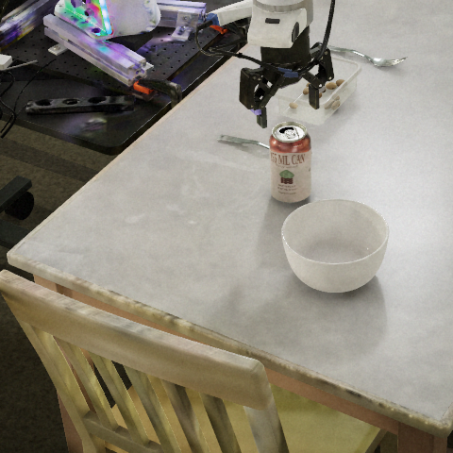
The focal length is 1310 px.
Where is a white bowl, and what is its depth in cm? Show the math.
Pixel: (330, 238)
Endpoints: (284, 245), (386, 245)
Size in the image = 386 - 284 = 102 px
Physical size ≈ 14.5 cm
Distance from the camera = focal length * physical size / size in the image = 1310 * 14.5 / 102 = 186.2 cm
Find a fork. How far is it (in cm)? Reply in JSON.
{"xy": [376, 60], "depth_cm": 239.3}
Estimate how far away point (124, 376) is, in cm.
289.6
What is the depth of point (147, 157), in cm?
223.5
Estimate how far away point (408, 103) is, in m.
2.28
